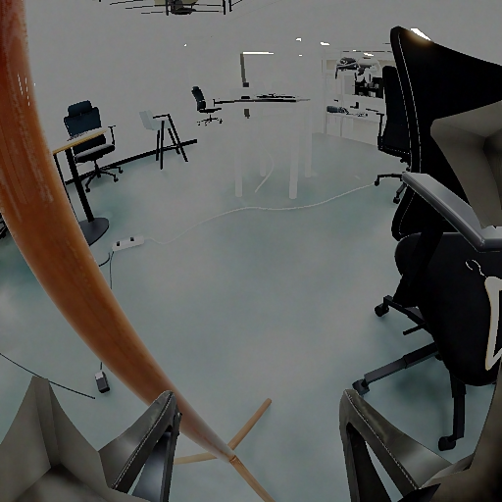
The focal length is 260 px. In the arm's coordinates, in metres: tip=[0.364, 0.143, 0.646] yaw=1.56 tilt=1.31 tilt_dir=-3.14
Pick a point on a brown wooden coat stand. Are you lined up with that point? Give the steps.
Brown wooden coat stand: pixel (29, 175)
Where the gripper would land if lowered straight down: (269, 481)
Gap right in the image ≈ -0.088 m
Gap up in the image ≈ 0.041 m
Image right, in the arm's axes = (cos(yaw), sin(yaw)) = (cos(1.56), sin(1.56)) = (0.011, 1.000)
Image up, in the arm's axes = (-sin(yaw), cos(yaw)) = (-1.000, 0.011)
Move = gap right × image right + gap up × image up = -0.088 × (0.011, 1.000) + 0.041 × (-1.000, 0.011) = (-0.042, -0.088) m
New position = tip + move = (0.364, 0.143) + (-0.042, -0.088) = (0.322, 0.055) m
Distance to move = √((-0.042)² + (-0.088)²) = 0.098 m
Lined up (within 0.02 m)? 0.098 ≥ 0.02, so no
